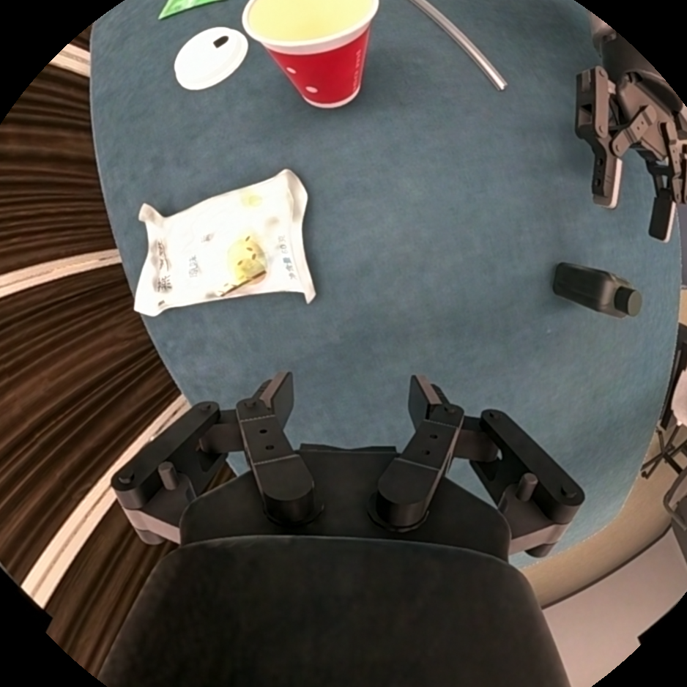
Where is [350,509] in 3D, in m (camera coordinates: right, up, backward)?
(0.002, -0.040, -0.060)

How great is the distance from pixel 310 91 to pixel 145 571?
2.804ft

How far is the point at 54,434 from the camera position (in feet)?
1.201

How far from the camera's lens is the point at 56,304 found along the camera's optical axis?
0.473 meters

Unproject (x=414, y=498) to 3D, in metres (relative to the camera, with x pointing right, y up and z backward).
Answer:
(0.015, -0.033, -0.053)

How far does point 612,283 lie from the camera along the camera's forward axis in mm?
147

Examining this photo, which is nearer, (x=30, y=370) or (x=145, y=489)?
(x=145, y=489)

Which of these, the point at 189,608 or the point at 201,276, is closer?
the point at 189,608

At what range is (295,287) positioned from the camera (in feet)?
0.744

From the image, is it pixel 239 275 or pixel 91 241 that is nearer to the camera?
pixel 239 275

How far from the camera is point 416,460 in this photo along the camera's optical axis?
7.0 centimetres

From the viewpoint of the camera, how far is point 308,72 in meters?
0.123

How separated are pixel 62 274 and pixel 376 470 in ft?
3.049

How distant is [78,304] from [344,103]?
2.704 feet

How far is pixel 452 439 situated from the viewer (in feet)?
0.259

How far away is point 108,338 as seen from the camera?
2.030ft

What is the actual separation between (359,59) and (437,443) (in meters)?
0.222
